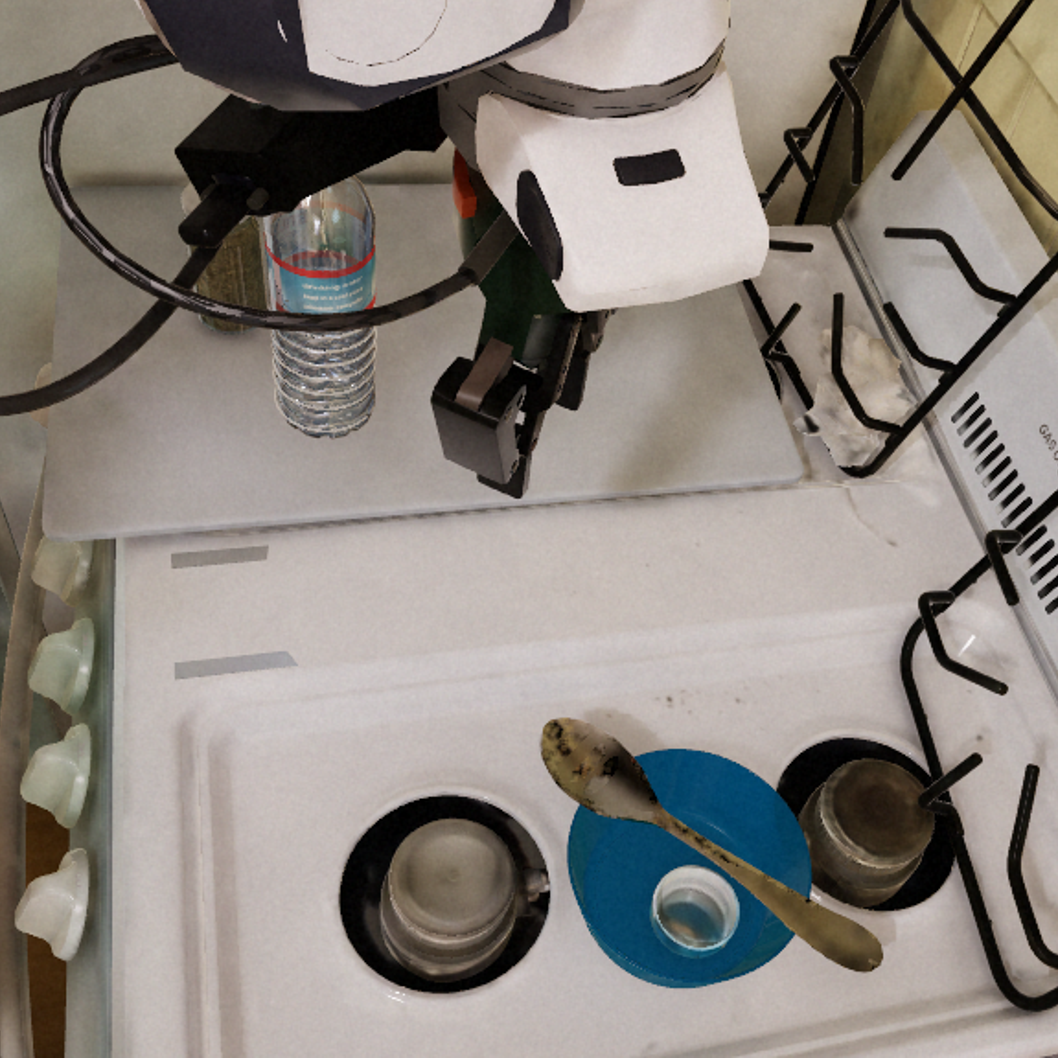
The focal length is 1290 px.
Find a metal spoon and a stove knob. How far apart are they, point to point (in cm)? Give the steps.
Metal spoon: at (575, 742), depth ~ 64.1 cm
Stove knob: at (67, 906), depth ~ 61.5 cm
Offset in the image plane ~ 25.2 cm
Depth offset = 64.1 - 61.5 = 2.6 cm
Total distance = sqrt(offset in the image plane**2 + depth offset**2) = sqrt(25.2**2 + 2.6**2) = 25.3 cm
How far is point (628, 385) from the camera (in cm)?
82.7
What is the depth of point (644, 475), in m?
0.783
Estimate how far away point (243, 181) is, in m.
0.395
